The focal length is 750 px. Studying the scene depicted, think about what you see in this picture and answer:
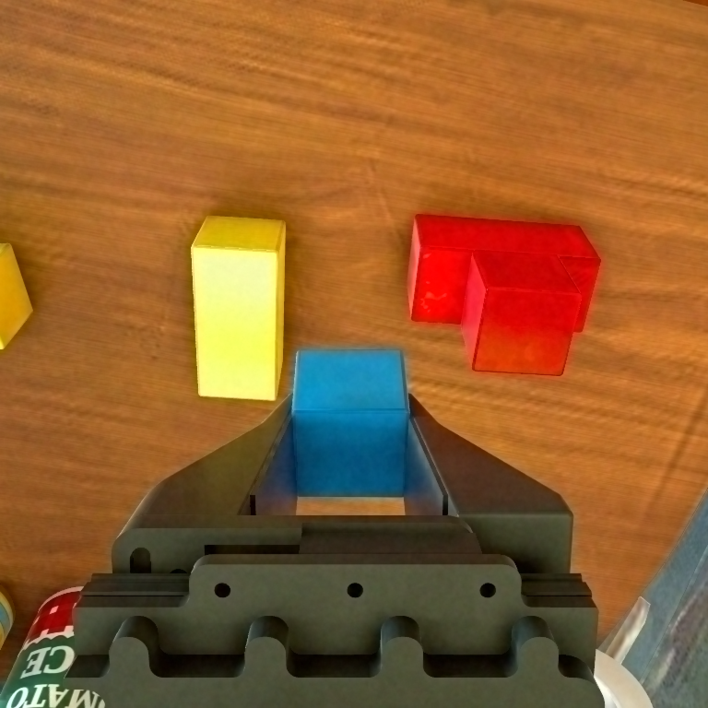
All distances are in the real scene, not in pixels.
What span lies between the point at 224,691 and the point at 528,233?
0.643 feet

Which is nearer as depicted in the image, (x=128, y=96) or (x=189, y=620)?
(x=189, y=620)

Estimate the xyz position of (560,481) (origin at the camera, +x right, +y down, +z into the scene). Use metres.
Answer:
(0.093, 0.057, 0.338)

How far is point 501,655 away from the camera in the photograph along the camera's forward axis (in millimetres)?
115

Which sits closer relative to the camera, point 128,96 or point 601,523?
point 128,96

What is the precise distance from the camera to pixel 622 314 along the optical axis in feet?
0.966

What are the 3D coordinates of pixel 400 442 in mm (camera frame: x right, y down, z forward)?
(12, 22, 188)

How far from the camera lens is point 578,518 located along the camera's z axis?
13.77 inches

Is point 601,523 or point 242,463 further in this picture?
point 601,523

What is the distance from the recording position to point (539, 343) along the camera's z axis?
0.233 metres

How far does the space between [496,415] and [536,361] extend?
0.285 ft

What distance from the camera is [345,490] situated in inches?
7.72

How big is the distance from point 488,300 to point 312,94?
9.3 centimetres

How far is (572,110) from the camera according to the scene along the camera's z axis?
0.254m

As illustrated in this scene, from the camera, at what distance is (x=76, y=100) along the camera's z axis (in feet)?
0.832

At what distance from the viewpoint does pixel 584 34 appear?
0.242 meters

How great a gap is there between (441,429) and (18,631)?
31.9cm
